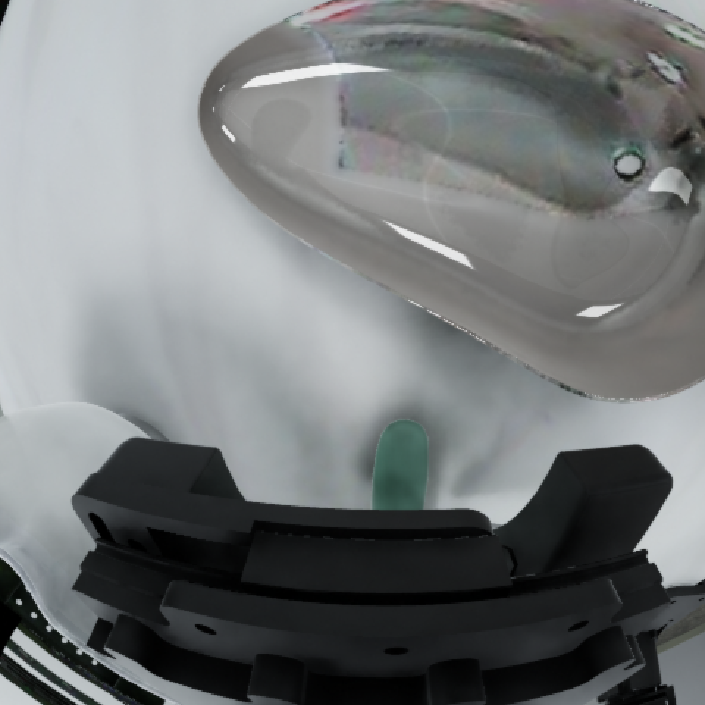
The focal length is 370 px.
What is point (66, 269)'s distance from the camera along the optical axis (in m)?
0.170

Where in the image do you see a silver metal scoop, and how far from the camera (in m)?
(642, 218), 0.085 m

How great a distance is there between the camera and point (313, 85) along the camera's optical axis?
0.319 feet

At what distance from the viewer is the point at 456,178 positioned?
0.100 metres

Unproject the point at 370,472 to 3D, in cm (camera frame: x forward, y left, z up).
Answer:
(16.8, -0.8, -5.7)

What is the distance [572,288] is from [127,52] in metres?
0.210

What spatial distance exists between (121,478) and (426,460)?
0.116 metres

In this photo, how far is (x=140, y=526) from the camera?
0.131ft

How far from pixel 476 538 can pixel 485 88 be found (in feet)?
0.374

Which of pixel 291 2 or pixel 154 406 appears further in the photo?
pixel 154 406

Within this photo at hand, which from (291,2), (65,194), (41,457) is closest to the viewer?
(291,2)

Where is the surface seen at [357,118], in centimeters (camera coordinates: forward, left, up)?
(9.9, 0.0, 7.4)

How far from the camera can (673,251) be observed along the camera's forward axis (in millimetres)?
83

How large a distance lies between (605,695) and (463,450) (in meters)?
0.301

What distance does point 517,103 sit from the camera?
8.4 cm

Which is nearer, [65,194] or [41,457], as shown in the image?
[41,457]

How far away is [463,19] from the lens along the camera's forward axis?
6.7 centimetres

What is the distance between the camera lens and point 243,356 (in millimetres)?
156
